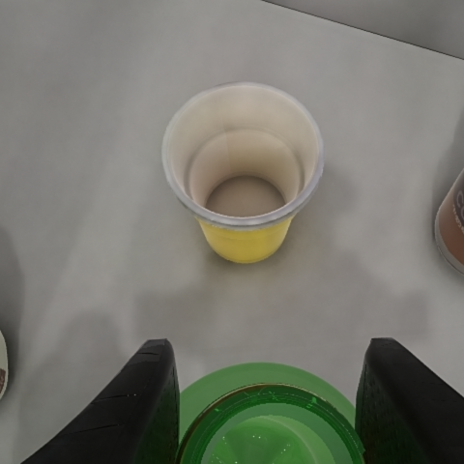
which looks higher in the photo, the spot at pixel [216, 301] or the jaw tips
In the photo, the spot at pixel [216, 301] appears higher than the jaw tips.
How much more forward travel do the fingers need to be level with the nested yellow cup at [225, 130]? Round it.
About 0.24 m, forward only.
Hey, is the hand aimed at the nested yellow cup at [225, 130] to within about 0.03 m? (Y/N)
Y.
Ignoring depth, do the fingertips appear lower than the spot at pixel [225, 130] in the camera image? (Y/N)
Y.
